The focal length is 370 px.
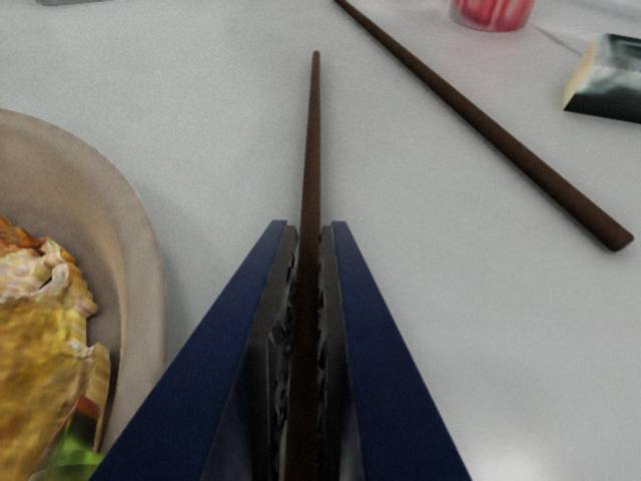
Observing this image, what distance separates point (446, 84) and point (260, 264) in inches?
5.76

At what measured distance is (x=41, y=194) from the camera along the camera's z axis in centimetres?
11.3

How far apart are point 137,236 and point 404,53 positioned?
0.16 m

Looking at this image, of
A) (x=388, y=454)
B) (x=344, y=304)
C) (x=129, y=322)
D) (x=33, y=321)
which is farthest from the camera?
(x=33, y=321)

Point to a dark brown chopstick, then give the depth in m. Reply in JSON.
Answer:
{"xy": [595, 220], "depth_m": 0.117}

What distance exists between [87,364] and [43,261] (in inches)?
1.60

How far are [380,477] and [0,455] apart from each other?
0.08 m

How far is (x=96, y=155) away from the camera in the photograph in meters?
0.10

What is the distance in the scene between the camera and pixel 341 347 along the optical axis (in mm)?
40

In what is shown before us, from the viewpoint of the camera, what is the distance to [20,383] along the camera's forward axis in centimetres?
7.8

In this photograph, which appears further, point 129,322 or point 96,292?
point 96,292

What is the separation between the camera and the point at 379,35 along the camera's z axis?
20.1 centimetres

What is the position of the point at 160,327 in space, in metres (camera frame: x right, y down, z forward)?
(-0.030, 0.016, 0.068)

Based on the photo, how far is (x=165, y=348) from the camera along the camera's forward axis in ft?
0.22

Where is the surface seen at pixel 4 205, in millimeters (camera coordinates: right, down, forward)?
(-104, -11, 120)

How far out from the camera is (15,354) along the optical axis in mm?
83

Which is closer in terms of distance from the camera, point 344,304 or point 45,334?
point 344,304

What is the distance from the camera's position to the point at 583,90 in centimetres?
15.9
